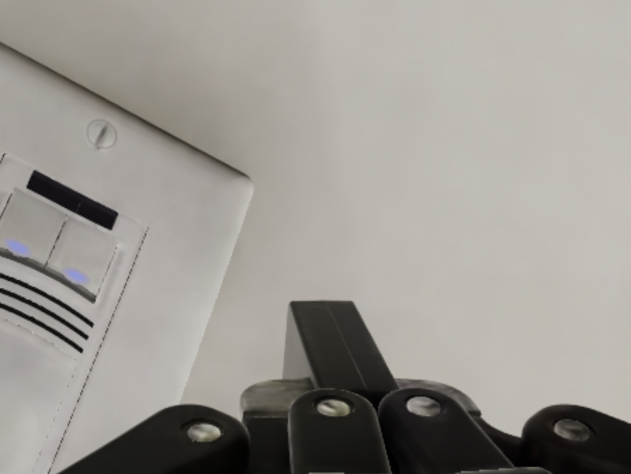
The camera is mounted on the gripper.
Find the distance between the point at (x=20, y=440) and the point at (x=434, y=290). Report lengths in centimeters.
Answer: 11.3 cm.
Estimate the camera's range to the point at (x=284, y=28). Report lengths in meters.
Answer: 0.249 m.
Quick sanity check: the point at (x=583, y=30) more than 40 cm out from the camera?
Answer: No.
